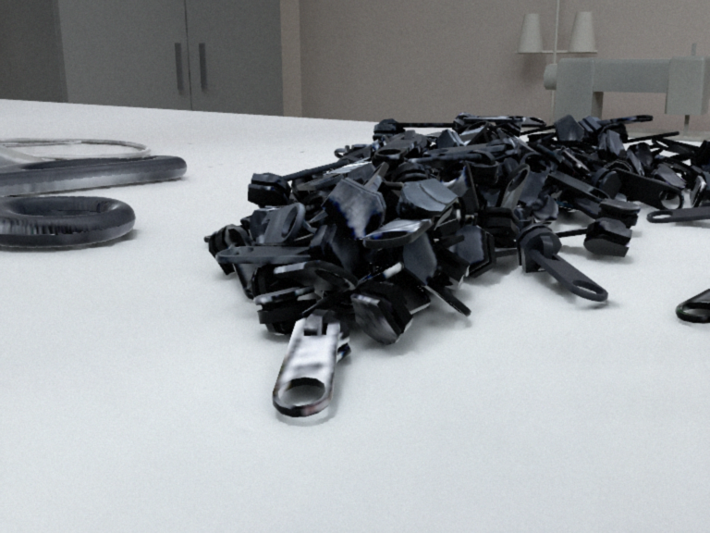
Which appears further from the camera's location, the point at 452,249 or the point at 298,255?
the point at 452,249

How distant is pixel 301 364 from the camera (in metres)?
0.127

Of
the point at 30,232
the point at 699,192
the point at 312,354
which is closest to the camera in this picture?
the point at 312,354

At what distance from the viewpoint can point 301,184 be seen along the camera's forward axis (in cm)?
22.8

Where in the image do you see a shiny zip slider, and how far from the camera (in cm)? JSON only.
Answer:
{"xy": [303, 352], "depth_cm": 13.1}

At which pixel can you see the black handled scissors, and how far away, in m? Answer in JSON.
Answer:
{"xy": [48, 223], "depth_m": 0.221}

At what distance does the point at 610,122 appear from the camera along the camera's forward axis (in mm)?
323

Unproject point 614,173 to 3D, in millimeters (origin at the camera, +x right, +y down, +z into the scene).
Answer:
(87, -31, 262)

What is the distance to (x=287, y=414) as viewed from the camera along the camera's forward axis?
0.385ft

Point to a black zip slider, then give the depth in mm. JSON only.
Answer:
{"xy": [417, 205], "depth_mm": 155}

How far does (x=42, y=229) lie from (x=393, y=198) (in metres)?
0.112

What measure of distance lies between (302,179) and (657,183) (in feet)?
0.395

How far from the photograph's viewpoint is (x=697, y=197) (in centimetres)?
26.4

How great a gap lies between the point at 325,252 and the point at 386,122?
15.4 cm

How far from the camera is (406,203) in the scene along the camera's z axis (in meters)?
0.156

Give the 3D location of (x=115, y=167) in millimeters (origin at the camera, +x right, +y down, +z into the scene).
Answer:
(-101, -41, 328)

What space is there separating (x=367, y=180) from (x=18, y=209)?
0.128 metres

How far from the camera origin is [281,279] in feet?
0.527

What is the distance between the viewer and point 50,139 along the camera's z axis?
493 mm

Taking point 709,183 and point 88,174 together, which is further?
point 88,174
